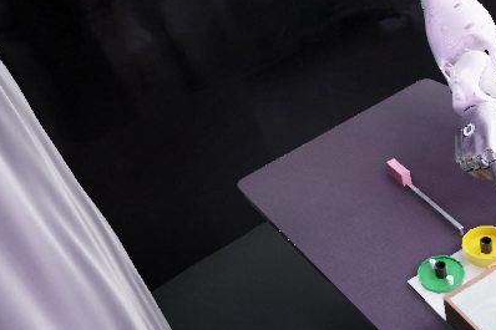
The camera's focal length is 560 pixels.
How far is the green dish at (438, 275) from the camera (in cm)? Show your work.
True size ≈ 7.4 cm
Edge pixels: (419, 278), (464, 270)
Size in pixels = √((464 - 419)² + (278 - 270)²) = 46 px
Distance = focal length × true size / size in pixels = 560 × 7.4 / 46 = 90.1 cm
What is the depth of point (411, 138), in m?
1.241
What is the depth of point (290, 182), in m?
1.223
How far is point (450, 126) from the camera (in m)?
1.243
